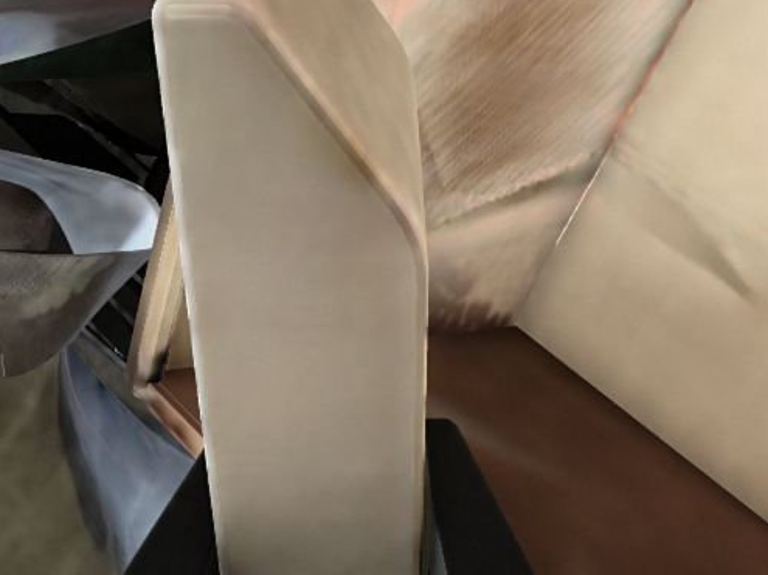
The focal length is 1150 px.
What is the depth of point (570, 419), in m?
0.268
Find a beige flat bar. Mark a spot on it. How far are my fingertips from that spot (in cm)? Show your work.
Where the fingertips would meet: at (333, 464), depth ≈ 12.6 cm
Beige flat bar: at (303, 155), depth ≈ 7.8 cm
Forward = object depth − fingertip depth = 7.8 − 12.6 = -4.8 cm
Right of the fingertips ≈ -0.1 cm
Down from the fingertips ≈ -3.4 cm
Distance = √(forward² + right² + down²) = √((-4.8)² + (-0.1)² + (-3.4)²) = 5.9 cm
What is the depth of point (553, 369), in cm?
28.7
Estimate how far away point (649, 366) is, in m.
0.280
